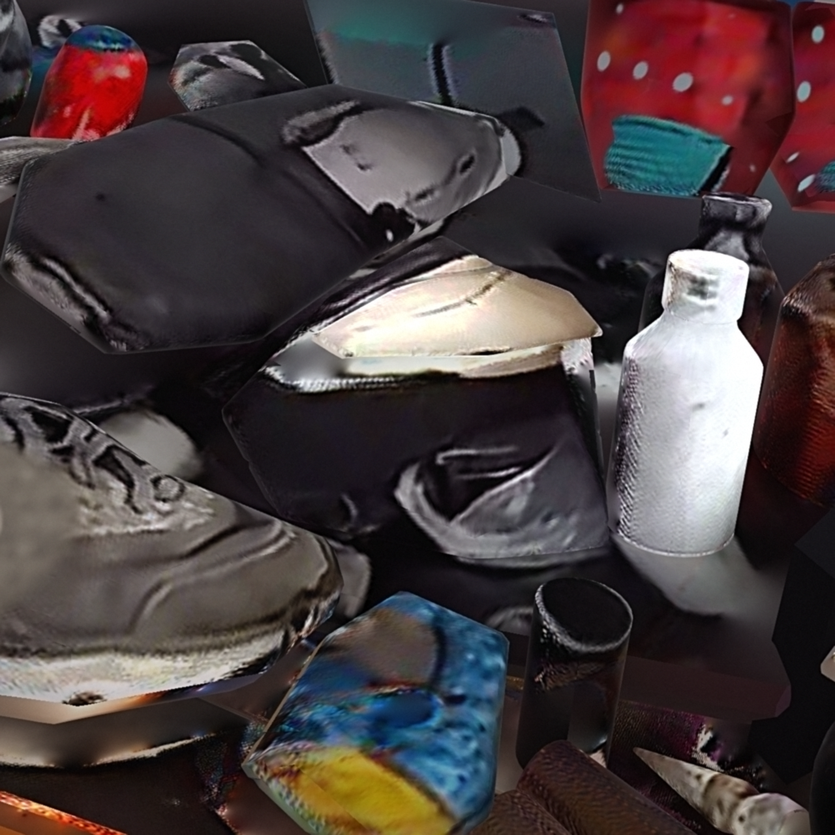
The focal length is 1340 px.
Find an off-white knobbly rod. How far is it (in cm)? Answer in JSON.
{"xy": [727, 796], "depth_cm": 39.9}
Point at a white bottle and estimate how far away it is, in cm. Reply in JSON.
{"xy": [678, 480], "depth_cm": 45.6}
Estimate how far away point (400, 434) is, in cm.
47.6
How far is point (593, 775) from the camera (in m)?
0.386
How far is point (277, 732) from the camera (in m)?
0.388
